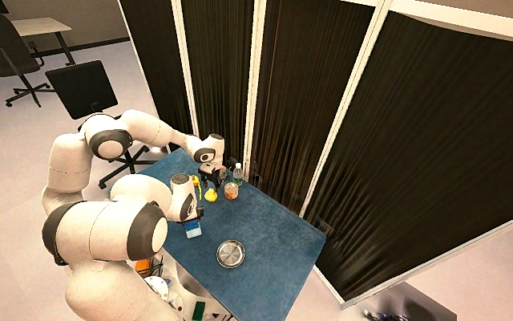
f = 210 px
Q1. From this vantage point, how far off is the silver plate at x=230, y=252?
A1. about 41.9 in

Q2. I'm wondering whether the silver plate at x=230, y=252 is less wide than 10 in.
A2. yes

